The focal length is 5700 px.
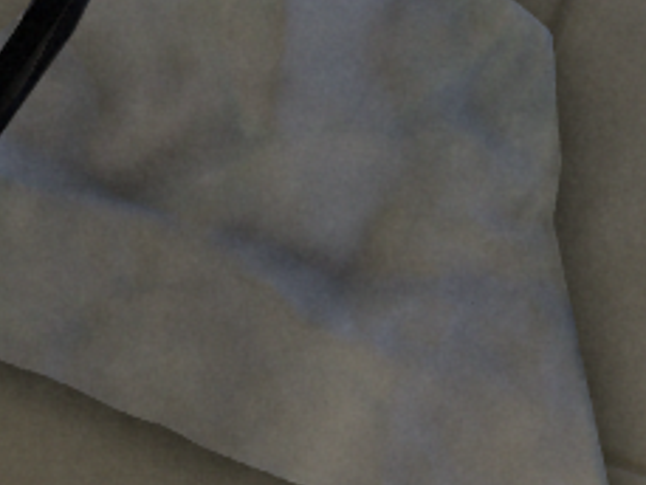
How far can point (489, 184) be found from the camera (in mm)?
1069

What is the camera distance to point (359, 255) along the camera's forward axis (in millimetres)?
1065

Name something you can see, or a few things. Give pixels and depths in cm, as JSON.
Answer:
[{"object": "crumpled white paper", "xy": [334, 125], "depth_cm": 106.0}]

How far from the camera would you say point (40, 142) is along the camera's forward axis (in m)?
1.078

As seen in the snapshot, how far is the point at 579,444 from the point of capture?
1.037 meters

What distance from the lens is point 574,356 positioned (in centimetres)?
104.9

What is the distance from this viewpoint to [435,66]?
107.0cm

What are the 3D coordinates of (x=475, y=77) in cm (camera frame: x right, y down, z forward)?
(2.9, -3.1, 107.3)

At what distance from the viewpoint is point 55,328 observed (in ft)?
3.439

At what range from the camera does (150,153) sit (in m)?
1.067

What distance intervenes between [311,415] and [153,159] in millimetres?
62

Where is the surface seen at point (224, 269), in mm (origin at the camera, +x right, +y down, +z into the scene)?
(-18, 5, 1052)
